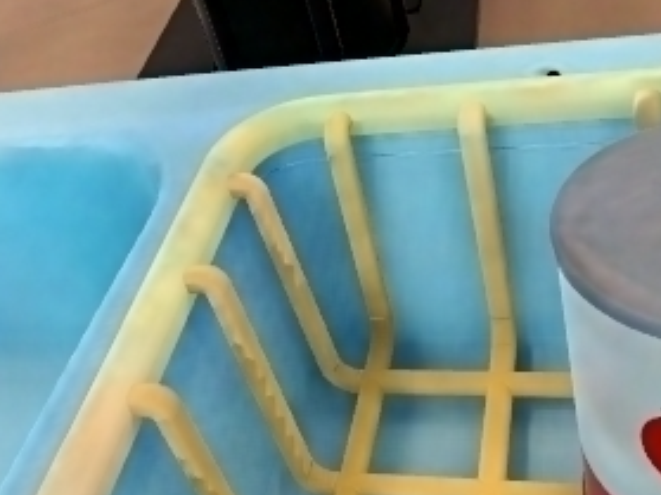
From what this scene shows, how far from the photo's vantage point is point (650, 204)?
0.135 metres

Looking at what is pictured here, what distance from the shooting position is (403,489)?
0.598 ft

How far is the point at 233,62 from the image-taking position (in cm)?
40.4

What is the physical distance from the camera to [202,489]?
15.0 centimetres

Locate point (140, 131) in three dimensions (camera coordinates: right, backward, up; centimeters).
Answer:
(-4.1, -20.9, 2.5)

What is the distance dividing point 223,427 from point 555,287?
2.80 inches

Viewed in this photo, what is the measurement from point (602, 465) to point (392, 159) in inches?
2.72

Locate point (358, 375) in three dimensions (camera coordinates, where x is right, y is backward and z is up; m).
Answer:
(0.005, -0.206, -0.026)

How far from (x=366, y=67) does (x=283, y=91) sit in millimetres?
18

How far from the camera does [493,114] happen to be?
18.1 cm

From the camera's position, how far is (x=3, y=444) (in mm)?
230

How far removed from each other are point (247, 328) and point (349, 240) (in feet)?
0.148

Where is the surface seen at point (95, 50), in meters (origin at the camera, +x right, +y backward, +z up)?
(-0.122, -0.503, 0.102)

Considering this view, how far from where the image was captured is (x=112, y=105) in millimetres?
221

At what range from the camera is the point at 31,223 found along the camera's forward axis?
0.227m

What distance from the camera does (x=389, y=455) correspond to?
0.651ft

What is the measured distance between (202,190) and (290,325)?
45 millimetres
